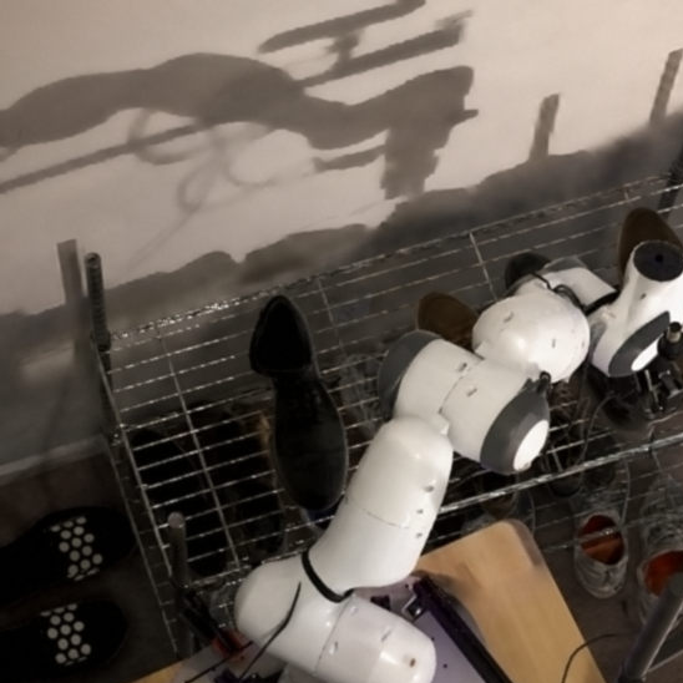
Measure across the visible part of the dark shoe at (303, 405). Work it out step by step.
Real span ≈ 31.0 cm
Endpoints: (277, 293), (327, 508)
Span in the image = √((327 − 277)² + (508 − 293)²) = 221 px
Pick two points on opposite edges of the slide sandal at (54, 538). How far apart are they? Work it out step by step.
Real span ≈ 12.2 cm
Endpoints: (46, 514), (71, 583)
Span in the image = √((71 − 46)² + (583 − 514)²) = 73 px
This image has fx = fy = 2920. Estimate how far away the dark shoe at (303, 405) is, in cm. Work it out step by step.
Distance from the camera = focal length × real span / span in the image = 2920 × 31.0 / 221 = 409.6 cm
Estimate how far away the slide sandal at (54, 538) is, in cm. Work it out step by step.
Distance from the camera = focal length × real span / span in the image = 2920 × 12.2 / 73 = 488.0 cm
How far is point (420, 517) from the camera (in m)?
3.401
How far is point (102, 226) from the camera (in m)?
3.892
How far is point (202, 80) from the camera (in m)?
3.580
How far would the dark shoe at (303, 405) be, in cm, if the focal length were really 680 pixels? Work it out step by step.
Distance from the camera = focal length × real span / span in the image = 680 × 31.0 / 221 = 95.4 cm
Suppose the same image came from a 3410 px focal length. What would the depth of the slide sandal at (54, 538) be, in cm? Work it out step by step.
Distance from the camera = focal length × real span / span in the image = 3410 × 12.2 / 73 = 569.9 cm
